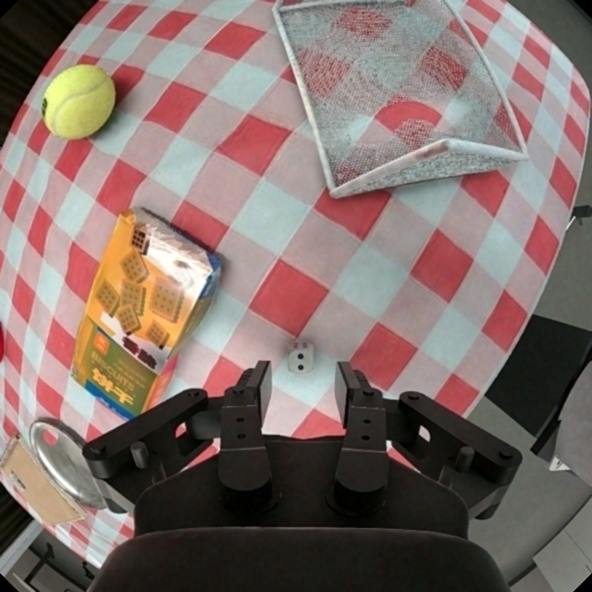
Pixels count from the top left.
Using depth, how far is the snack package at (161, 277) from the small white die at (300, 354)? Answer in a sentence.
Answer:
The direct distance between the snack package at (161, 277) and the small white die at (300, 354) works out to 104 mm.
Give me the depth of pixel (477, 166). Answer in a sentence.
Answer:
The distance between the lens and pixel (477, 166) is 147 mm.
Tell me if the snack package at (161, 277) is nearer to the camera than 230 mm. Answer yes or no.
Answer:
yes
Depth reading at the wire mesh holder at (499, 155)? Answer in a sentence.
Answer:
The wire mesh holder at (499, 155) is at a depth of 111 mm.
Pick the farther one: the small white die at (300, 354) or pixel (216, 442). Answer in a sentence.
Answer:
Given the small white die at (300, 354) and pixel (216, 442), the farther one from the lens is pixel (216, 442).
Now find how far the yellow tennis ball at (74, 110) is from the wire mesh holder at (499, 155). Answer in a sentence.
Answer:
From the wire mesh holder at (499, 155) to the yellow tennis ball at (74, 110) it is 280 mm.
